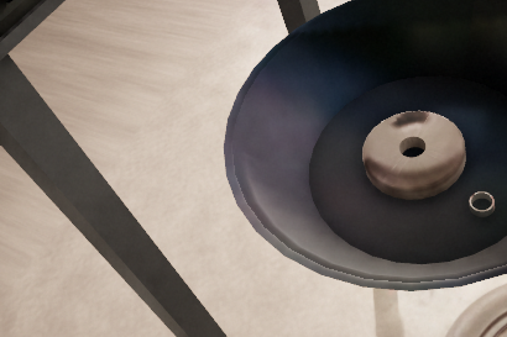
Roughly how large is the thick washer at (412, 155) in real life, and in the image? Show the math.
Actual size ≈ 5.3 cm
Opposite edges: (362, 155), (466, 155)
Size in the image = 466 - 362 = 104 px
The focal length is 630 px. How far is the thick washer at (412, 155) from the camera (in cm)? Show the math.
Depth = focal length × actual size / size in the image = 630 × 5.3 / 104 = 32.1 cm
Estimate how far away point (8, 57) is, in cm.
53.1
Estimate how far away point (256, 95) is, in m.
0.341
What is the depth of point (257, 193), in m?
0.299
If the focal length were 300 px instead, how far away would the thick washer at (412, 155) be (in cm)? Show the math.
Depth = focal length × actual size / size in the image = 300 × 5.3 / 104 = 15.3 cm
